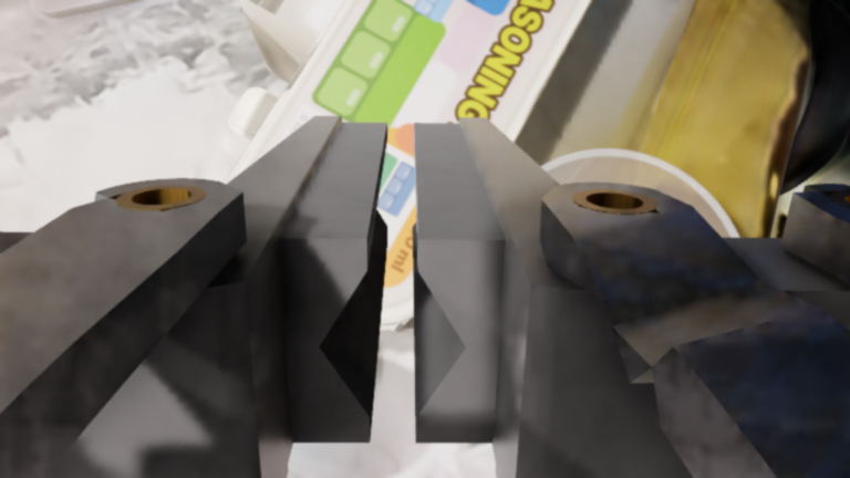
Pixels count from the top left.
<question>Along the approach direction, how far must the gripper still advance to reach pixel x=428, y=103 (meters)?</question>
<answer>0.144 m from the fingertips.</answer>
<question>Left or right of the claw is pixel x=96, y=134?</question>
<answer>For pixel x=96, y=134, it's left.</answer>
<question>How far do the fingertips need to slide left or right to match up with pixel x=428, y=103 (meters)?</question>
<answer>0.009 m to the right, more or less.</answer>
<question>Along the approach axis only, how far from the fingertips to pixel x=142, y=137 (meters)?</question>
<answer>Estimated 0.222 m.</answer>
<question>Pixel x=142, y=137: left or right of the hand?</question>
<answer>Left, that's it.</answer>
<question>Tell me whether the jaws would still fall short of pixel x=96, y=134 once pushed 0.17 m along their axis. Answer yes or no.</question>
<answer>yes</answer>
